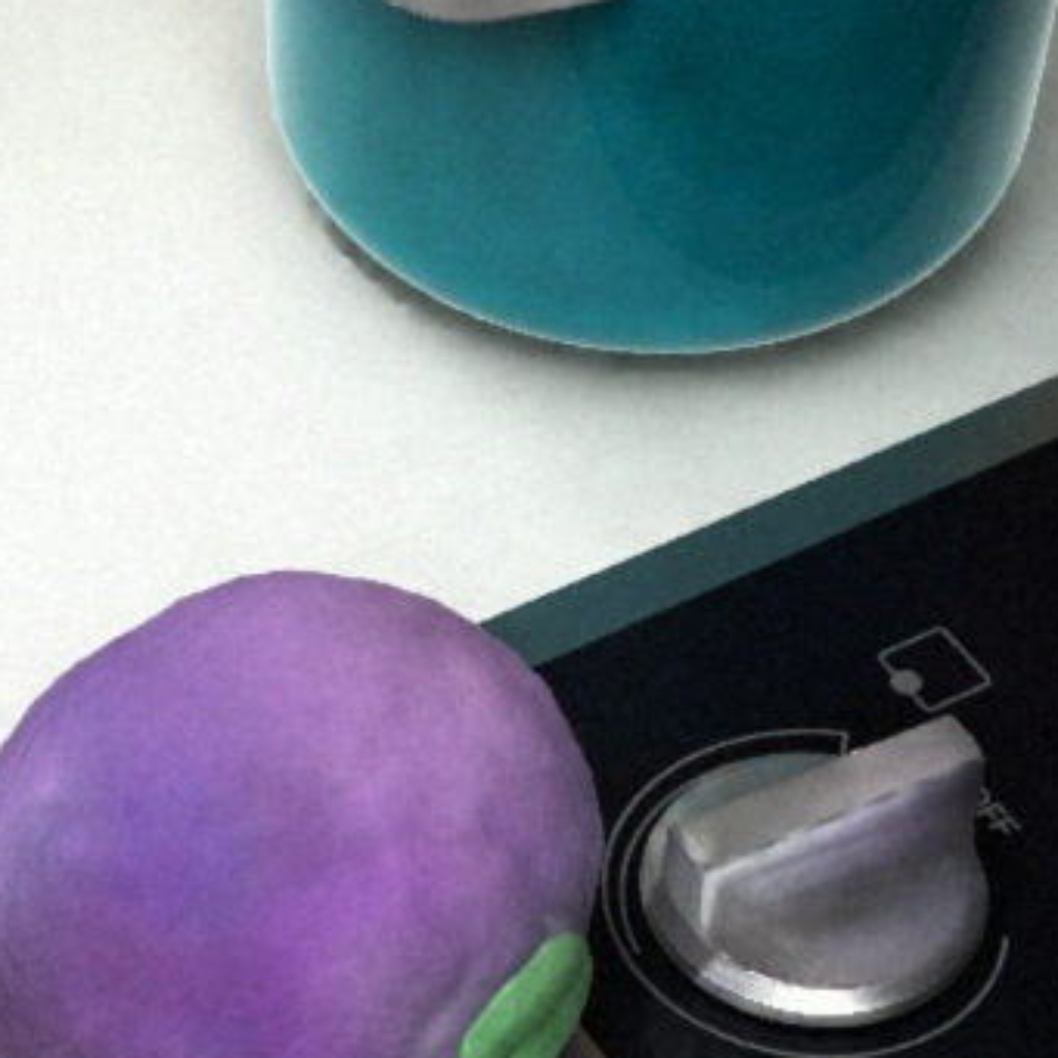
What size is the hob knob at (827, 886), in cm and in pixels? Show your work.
True span ~ 4.1 cm
Edges: (648, 926), (976, 854)
Apparent span = sqrt((976 - 648)**2 + (926 - 854)**2) = 336 px
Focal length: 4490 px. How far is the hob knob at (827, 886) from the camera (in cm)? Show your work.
Distance = focal length * true span / apparent span = 4490 * 4.1 / 336 = 54.8 cm
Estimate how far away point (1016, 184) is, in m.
0.645
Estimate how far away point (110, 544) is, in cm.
59.3
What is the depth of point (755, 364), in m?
0.619
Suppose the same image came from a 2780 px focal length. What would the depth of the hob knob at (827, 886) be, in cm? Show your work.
Distance = focal length * true span / apparent span = 2780 * 4.1 / 336 = 33.9 cm
